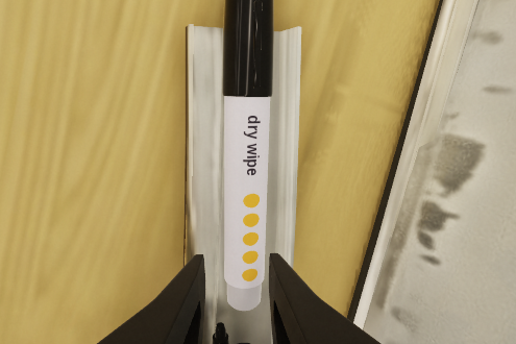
Question: What width must the gripper clear to close on the white marker @ 249,141?
Answer: 0.6 in.

Question: Camera-to-white marker @ 249,141 range?
Options: 8.3 in | 1.4 in | 4.6 in | 2.6 in
Answer: 4.6 in

